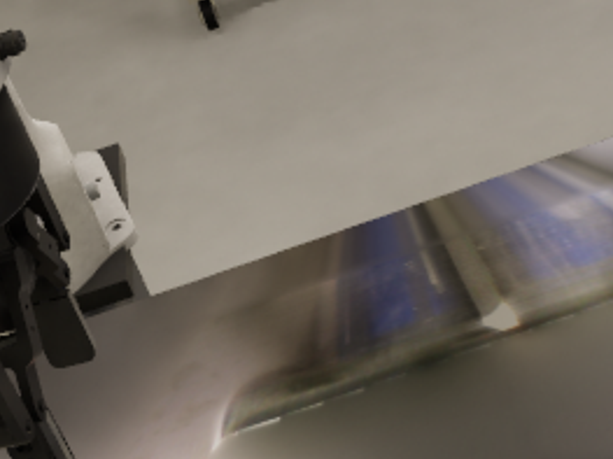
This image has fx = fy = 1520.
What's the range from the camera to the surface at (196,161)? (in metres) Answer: Roughly 2.63 metres
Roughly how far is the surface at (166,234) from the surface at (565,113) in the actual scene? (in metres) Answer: Roughly 0.66 metres
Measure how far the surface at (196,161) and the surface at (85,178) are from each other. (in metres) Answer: Roughly 1.39 metres
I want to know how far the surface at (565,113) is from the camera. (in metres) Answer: Roughly 2.40 metres
